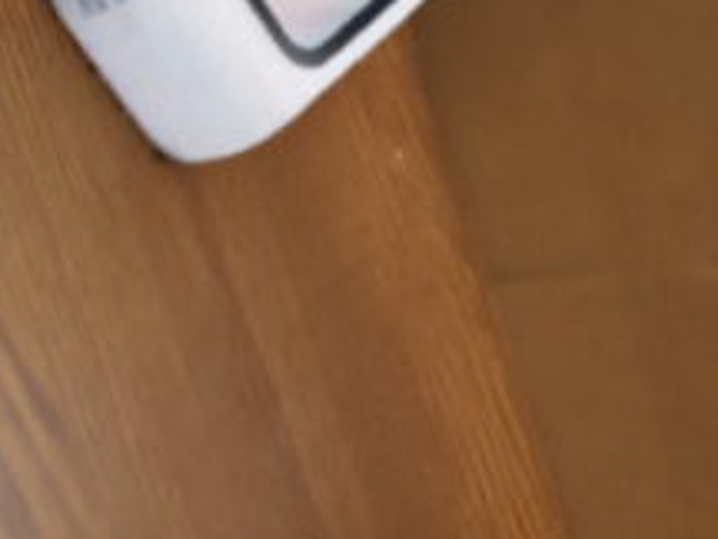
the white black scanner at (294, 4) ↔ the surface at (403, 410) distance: 19 centimetres
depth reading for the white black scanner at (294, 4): 39 centimetres
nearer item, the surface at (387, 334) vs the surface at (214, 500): the surface at (214, 500)
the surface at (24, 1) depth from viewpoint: 36 centimetres
